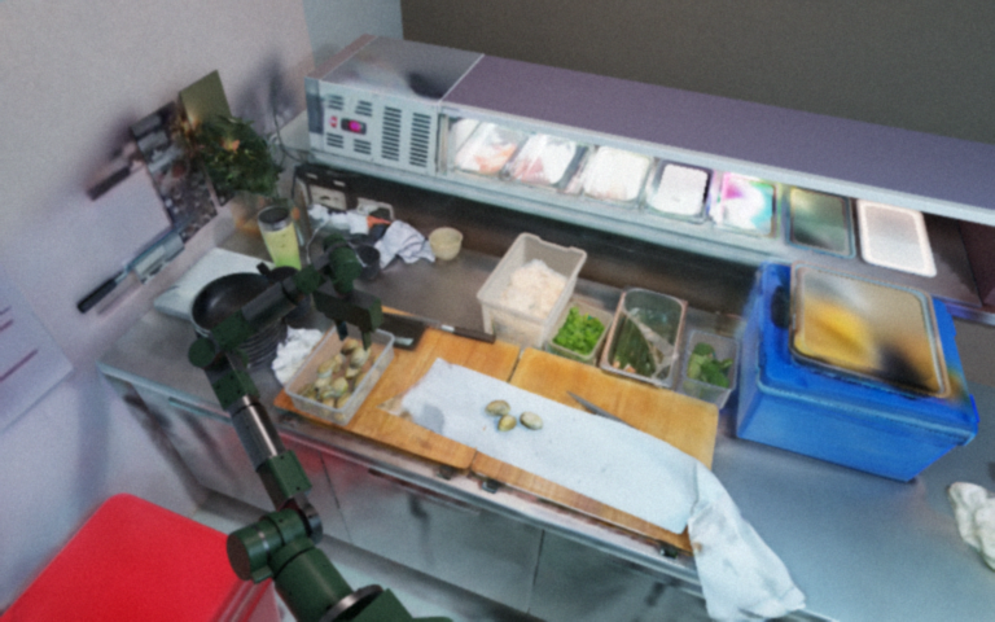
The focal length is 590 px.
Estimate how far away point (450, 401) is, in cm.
140.0
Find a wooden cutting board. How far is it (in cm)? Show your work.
Location: (673, 415)
Endpoints: (522, 355), (714, 438)
Size in the image = √((714 − 522)² + (438 − 355)²) = 209 px
Physical size ≈ 49.3 cm
Distance = focal length × physical size ÷ size in the image = 590 × 49.3 ÷ 209 = 139.2 cm
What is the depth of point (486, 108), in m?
1.58
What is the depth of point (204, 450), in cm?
178.7
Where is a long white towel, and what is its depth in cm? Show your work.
Location: (724, 553)
Endpoints: (431, 367), (804, 603)
Size in the image = √((804 − 431)² + (603 − 367)²) = 441 px
Physical size ≈ 92.1 cm
Distance = focal length × physical size ÷ size in the image = 590 × 92.1 ÷ 441 = 123.2 cm
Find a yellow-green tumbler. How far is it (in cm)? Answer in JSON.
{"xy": [277, 226], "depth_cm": 160.6}
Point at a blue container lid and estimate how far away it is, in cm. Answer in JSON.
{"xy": [945, 412], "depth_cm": 116.4}
